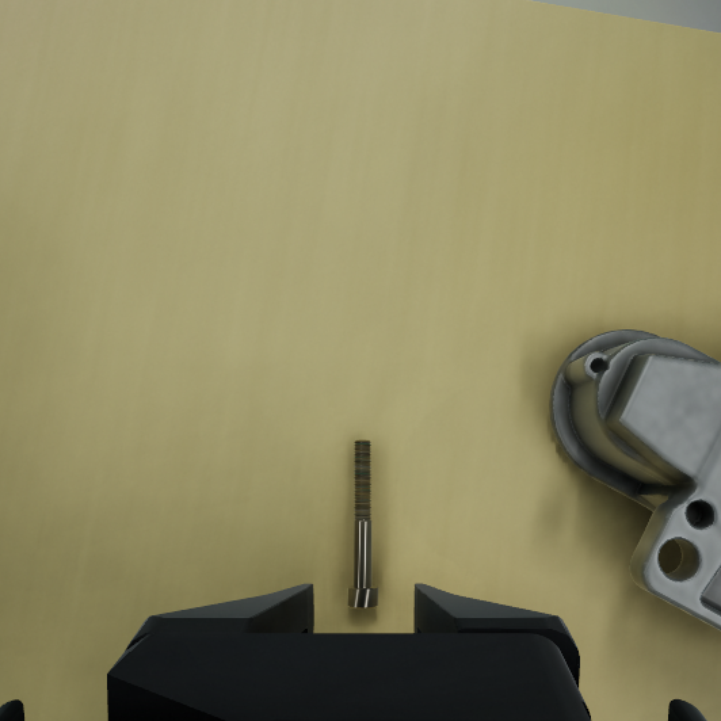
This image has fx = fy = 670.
> Tell me: the grey metal housing at 683,447 or pixel 556,407, which is nearer the camera?
The grey metal housing at 683,447
> Let me know the depth of pixel 323,648.
105 mm
> Distance of pixel 556,407 relative to the grey metal housing at 683,447?
41 mm
> What's the depth of pixel 708,359 in this frame?
187 mm
> Looking at this photo, what's the depth of pixel 289,625?
146 mm
> Are the camera and pixel 392,716 separated by more than 200 mm? Write 1 for yes and 0 for no.
0
> the camera and pixel 172,693 less than 230 mm apart? Write 1 for yes and 0 for no.
1
> What depth would a depth sensor at the camera report for pixel 367,591?
197 mm
